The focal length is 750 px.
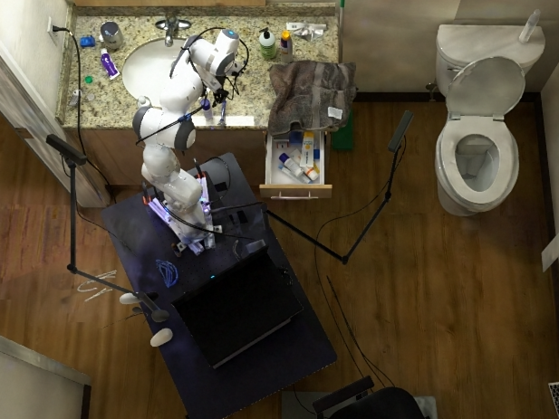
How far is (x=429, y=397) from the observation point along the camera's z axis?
141.02 inches

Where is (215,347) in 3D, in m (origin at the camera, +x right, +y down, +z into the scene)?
(-0.244, 0.527, 2.841)

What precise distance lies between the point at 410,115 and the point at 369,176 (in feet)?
3.586

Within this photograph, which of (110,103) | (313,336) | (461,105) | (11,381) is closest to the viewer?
(11,381)

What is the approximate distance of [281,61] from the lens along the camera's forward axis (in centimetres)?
328.6

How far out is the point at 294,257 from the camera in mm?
3847

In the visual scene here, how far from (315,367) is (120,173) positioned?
1.493 m

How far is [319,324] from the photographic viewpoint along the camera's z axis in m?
3.009

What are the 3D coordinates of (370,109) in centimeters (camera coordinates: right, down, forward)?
(49.8, -55.3, 411.7)

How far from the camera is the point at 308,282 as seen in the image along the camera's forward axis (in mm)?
3799

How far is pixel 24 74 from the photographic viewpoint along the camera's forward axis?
280.6cm

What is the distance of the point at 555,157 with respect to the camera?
3.751 m

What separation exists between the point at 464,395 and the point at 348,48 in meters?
1.769

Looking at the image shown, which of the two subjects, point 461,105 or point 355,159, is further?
point 355,159

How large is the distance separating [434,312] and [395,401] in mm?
728

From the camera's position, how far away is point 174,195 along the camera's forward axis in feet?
9.092

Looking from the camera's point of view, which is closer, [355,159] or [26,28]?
[26,28]

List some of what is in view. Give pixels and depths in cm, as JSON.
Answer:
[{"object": "drawer", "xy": [274, 176], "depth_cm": 323.7}, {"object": "toilet lid", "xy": [482, 87], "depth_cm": 343.0}, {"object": "toilet seat", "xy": [448, 151], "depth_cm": 355.9}, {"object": "towel", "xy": [315, 82], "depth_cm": 322.3}, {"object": "black electronic equipment", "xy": [221, 333], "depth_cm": 285.9}]
